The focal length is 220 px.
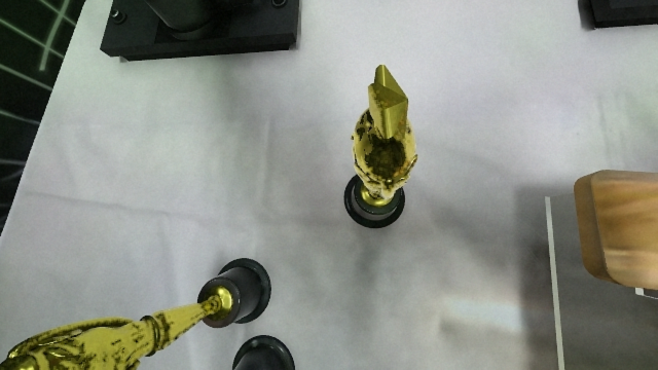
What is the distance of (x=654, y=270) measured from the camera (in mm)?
100

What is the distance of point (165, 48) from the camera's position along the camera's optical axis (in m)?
0.22

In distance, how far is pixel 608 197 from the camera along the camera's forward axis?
0.11 m

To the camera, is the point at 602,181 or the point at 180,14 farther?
the point at 180,14

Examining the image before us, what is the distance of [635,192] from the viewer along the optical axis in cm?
10.8

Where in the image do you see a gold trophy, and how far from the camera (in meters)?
[236, 285], 0.151 meters

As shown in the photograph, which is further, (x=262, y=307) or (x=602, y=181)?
(x=262, y=307)

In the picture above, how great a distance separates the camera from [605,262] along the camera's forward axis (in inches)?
4.06

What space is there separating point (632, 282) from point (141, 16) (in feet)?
1.38

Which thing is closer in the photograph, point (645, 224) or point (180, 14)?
point (645, 224)

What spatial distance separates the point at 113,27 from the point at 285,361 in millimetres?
363

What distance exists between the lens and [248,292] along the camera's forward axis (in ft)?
0.51

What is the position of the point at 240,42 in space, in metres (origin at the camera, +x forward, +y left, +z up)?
(0.212, 0.087, 0.139)

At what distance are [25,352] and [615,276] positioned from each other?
9.21 inches

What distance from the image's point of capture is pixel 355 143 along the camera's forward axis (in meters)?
0.07

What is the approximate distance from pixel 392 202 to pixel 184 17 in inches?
9.53

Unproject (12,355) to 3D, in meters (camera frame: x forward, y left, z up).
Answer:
(0.069, 0.100, -0.054)

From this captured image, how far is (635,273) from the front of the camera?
10.0 centimetres
